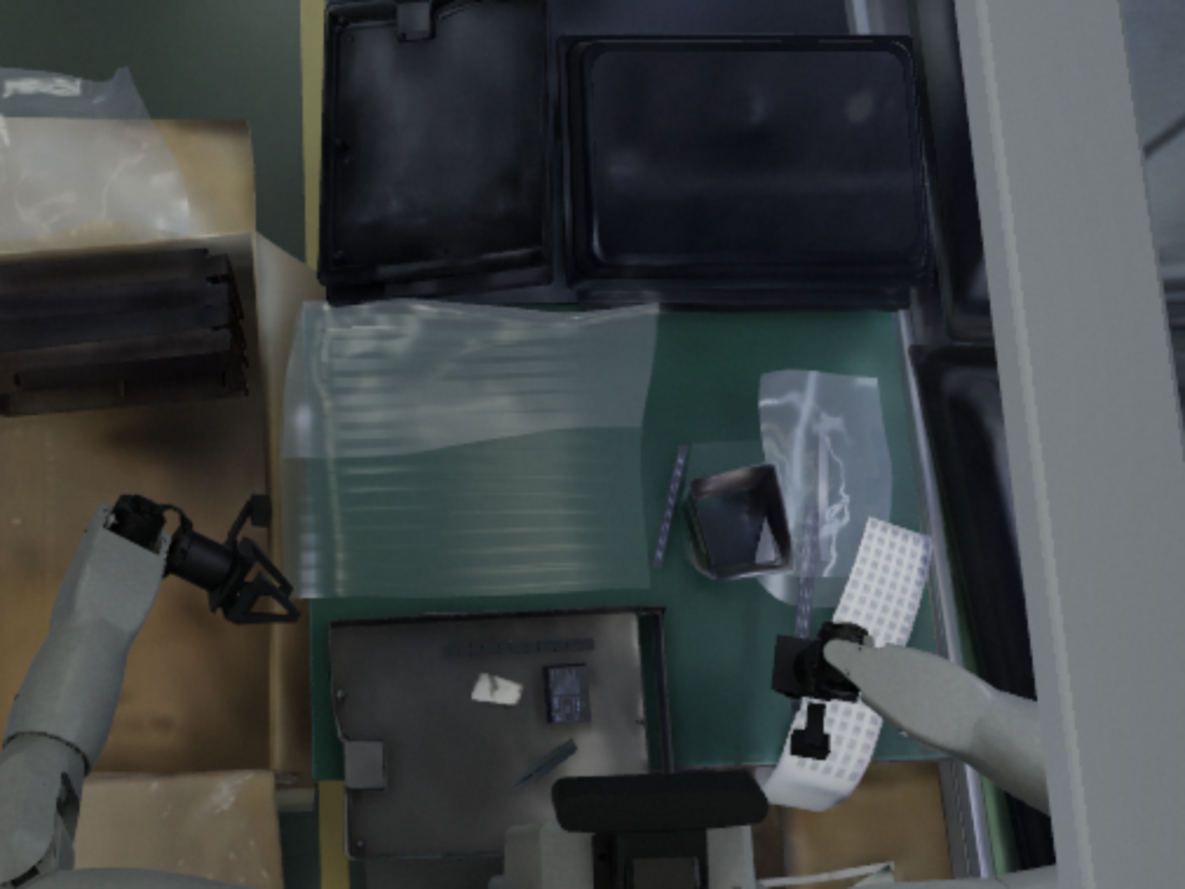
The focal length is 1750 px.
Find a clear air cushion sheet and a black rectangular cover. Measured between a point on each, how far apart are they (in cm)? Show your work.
Clear air cushion sheet: pixel (449, 472), depth ≈ 229.8 cm
Black rectangular cover: pixel (674, 167), depth ≈ 224.4 cm
Difference across the image ≈ 48.7 cm
Depth difference = 229.8 − 224.4 = 5.4 cm
Straight-line distance = √(difference across the image² + depth difference²) = √(48.7² + 5.4²) = 49.0 cm
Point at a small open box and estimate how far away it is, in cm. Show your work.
Pixel: (716, 524)
Opposite edges: (725, 471), (745, 579)
Apparent size = √((745 − 725)² + (579 − 471)²) = 110 px
True size ≈ 14.0 cm
Depth = focal length × true size / apparent size = 1750 × 14.0 / 110 = 222.7 cm
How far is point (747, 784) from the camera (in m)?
1.45
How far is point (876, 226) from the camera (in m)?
2.24
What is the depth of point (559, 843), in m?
1.52
